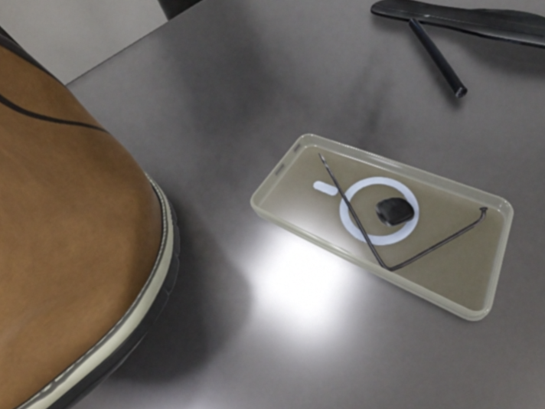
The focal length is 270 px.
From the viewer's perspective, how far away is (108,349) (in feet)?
0.374

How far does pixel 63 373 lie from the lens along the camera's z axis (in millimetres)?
112

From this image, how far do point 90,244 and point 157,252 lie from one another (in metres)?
0.030

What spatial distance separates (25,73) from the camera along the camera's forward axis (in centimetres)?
19.1

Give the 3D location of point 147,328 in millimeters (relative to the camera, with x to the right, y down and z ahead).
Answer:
(-49, 52, 124)

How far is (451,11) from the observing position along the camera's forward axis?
0.290m

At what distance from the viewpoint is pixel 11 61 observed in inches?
7.43

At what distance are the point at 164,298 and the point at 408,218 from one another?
144mm

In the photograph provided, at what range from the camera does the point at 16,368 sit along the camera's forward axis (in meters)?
0.115

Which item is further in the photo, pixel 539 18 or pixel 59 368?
pixel 539 18

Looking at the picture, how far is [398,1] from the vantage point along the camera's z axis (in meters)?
0.327

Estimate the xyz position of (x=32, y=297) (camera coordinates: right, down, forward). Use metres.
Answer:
(-0.101, 0.041, 0.139)

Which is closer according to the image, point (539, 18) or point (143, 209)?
point (143, 209)

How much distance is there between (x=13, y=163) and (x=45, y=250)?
2.00 inches

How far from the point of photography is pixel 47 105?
190 mm

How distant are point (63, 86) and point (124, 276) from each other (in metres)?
0.152

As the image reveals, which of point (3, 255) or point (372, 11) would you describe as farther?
point (372, 11)
